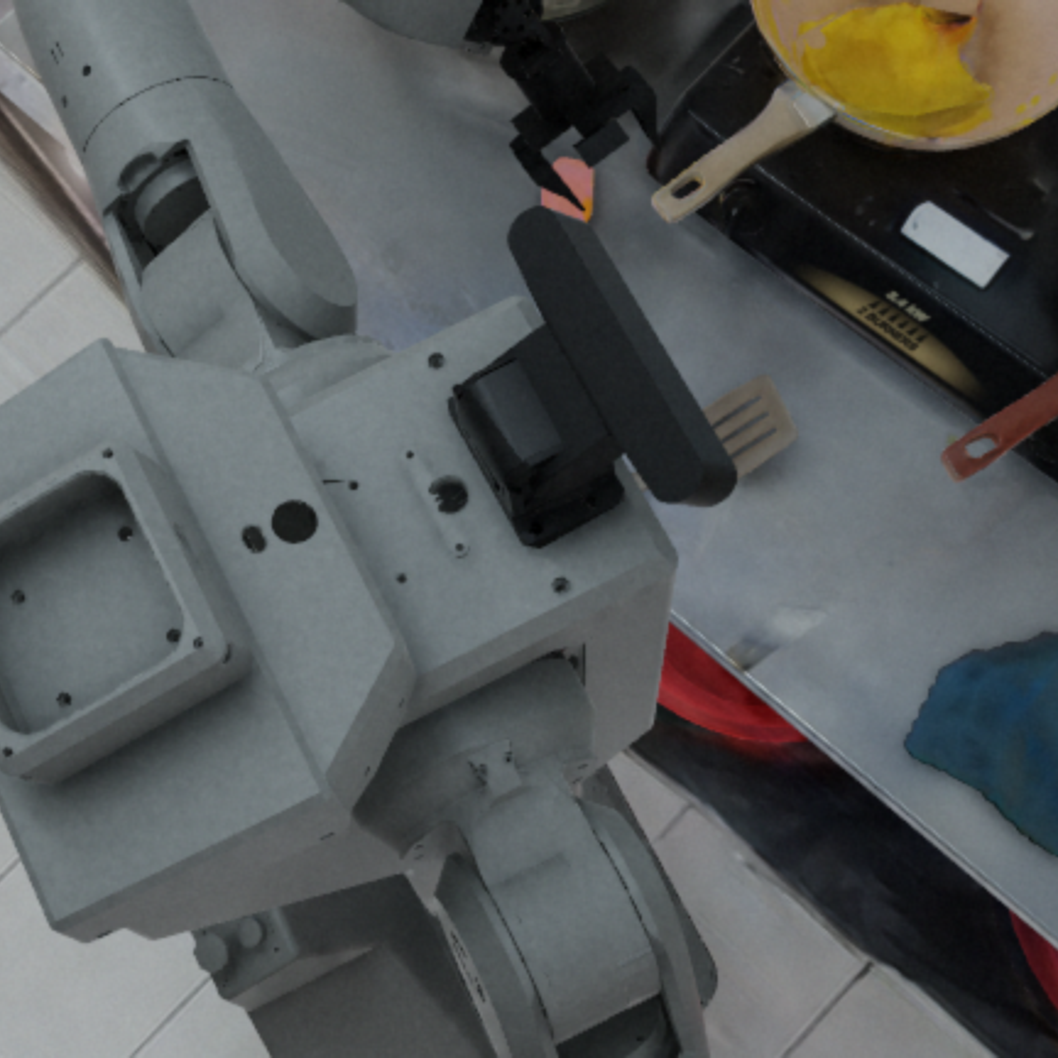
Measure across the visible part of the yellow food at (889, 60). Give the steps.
Real size ≈ 13.9 cm
Edge pixels: (806, 73), (957, 51)
Size in the image = √((957 - 806)² + (73 - 51)²) = 153 px
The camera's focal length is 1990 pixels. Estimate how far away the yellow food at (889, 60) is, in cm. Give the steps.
Distance = focal length × real size / size in the image = 1990 × 13.9 / 153 = 180.8 cm
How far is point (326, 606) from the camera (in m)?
0.992
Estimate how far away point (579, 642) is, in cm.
110.8
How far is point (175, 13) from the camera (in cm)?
129.9
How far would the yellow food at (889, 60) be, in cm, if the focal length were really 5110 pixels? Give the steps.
Distance = focal length × real size / size in the image = 5110 × 13.9 / 153 = 464.2 cm
